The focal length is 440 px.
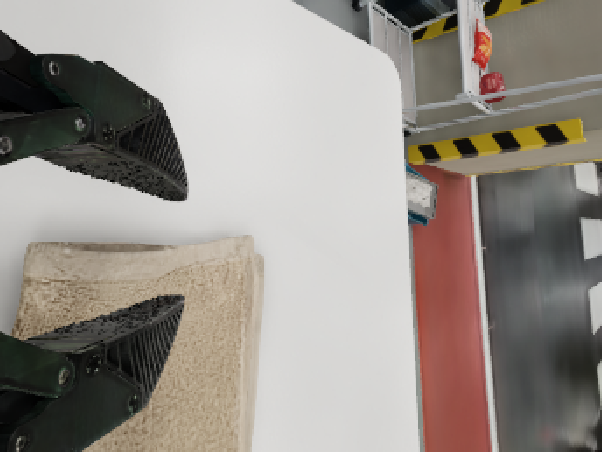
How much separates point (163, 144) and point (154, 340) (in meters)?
0.07

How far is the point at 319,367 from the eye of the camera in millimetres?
420

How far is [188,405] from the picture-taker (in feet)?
1.03

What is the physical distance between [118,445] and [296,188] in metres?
0.23

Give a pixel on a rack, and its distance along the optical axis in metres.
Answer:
[468, 4], 1.666 metres

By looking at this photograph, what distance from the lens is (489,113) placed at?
1.79 meters

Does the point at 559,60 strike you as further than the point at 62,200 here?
Yes

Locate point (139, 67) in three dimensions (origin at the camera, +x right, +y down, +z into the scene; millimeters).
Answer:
(-108, -110, 299)

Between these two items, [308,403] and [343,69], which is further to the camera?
[343,69]

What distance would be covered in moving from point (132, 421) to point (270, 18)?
329 millimetres

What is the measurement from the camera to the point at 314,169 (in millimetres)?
423

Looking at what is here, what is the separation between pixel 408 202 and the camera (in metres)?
2.00

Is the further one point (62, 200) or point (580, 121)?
point (580, 121)

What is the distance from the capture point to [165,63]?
0.31m

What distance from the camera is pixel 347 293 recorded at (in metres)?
0.45

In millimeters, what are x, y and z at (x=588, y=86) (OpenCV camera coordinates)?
(1167, -565, 1607)

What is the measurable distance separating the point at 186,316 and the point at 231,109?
16.1cm

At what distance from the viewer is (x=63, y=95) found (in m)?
0.12
